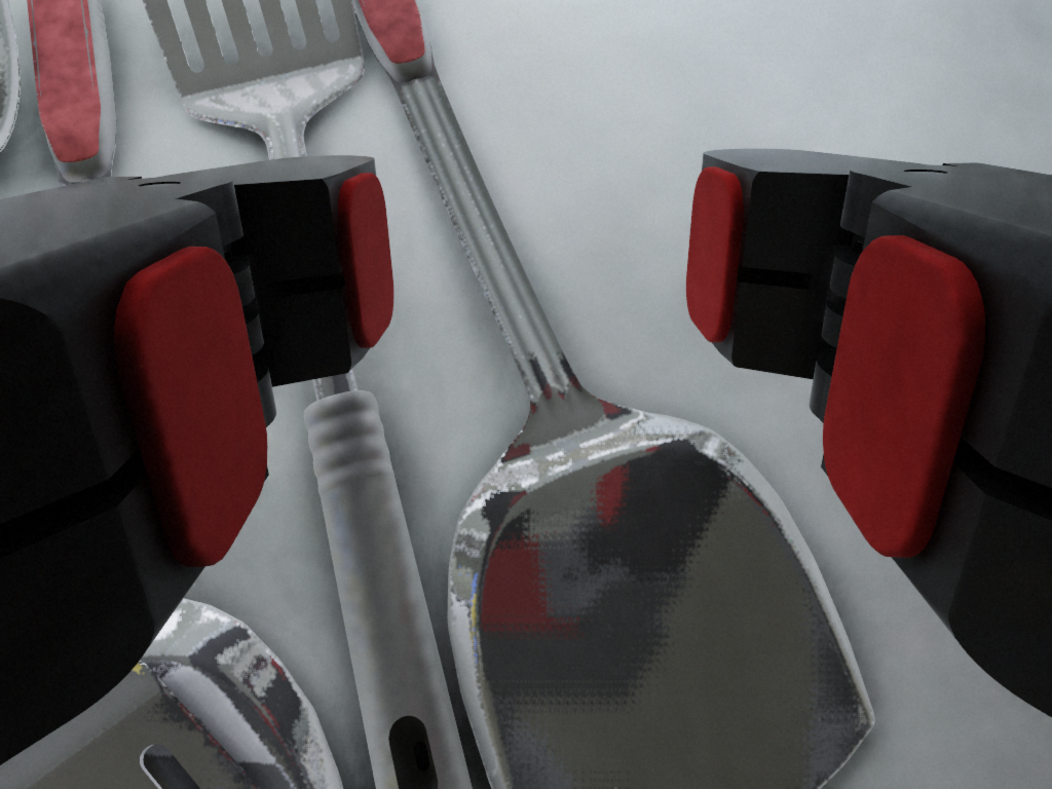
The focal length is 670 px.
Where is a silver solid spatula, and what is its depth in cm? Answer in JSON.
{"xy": [725, 669], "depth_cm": 15.4}
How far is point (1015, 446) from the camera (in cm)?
5.9
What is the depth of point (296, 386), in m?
0.20
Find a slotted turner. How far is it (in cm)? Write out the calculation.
Position in the image: (357, 475)
Edge pixels: (339, 596), (418, 576)
Size in the image = sqrt((418 - 339)^2 + (596 - 576)^2) = 81 px
True size ≈ 1.9 cm
Distance from the camera = focal length * true size / size in the image = 670 * 1.9 / 81 = 15.7 cm
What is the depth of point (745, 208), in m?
0.12
